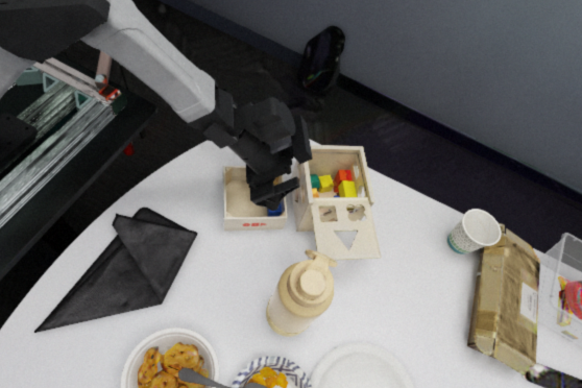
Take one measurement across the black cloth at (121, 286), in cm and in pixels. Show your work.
True span: about 14.6 cm
Edge pixels: (90, 265), (151, 306)
Span in the image = sqrt((151 - 90)^2 + (306 - 265)^2) = 73 px
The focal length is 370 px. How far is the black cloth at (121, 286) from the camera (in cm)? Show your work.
Depth = focal length * true span / span in the image = 370 * 14.6 / 73 = 74.0 cm
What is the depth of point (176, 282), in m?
0.746
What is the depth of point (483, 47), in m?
1.634
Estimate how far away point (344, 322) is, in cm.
77.5
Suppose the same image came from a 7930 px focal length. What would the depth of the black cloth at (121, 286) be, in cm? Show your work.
Depth = focal length * true span / span in the image = 7930 * 14.6 / 73 = 1586.0 cm
